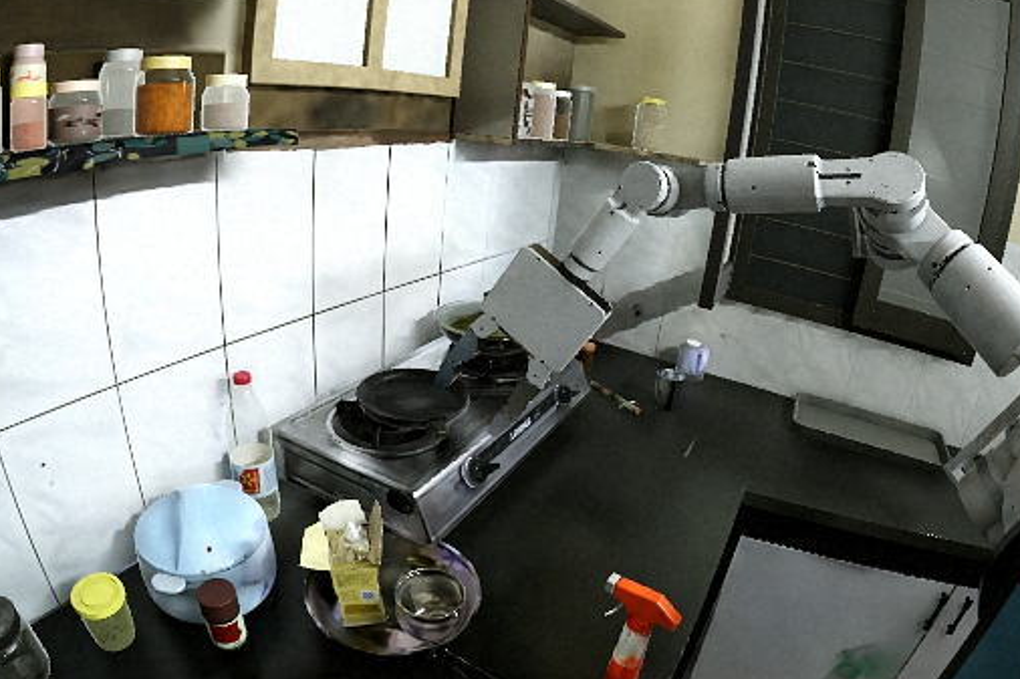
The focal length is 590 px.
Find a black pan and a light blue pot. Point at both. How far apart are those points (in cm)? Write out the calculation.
Black pan: pixel (436, 410), depth ≈ 99.6 cm
Light blue pot: pixel (263, 573), depth ≈ 73.7 cm
Difference in the image plane ≈ 30.3 cm
Depth difference = 99.6 - 73.7 = 25.9 cm
Total distance = sqrt(difference in the image plane^2 + depth difference^2) = sqrt(30.3^2 + 25.9^2) = 39.9 cm
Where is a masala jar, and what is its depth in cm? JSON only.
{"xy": [156, 95], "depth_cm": 51.9}
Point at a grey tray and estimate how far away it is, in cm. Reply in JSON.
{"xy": [851, 426], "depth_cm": 148.0}
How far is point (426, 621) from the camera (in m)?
0.697
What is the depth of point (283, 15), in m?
0.757
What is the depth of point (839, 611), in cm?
118.2
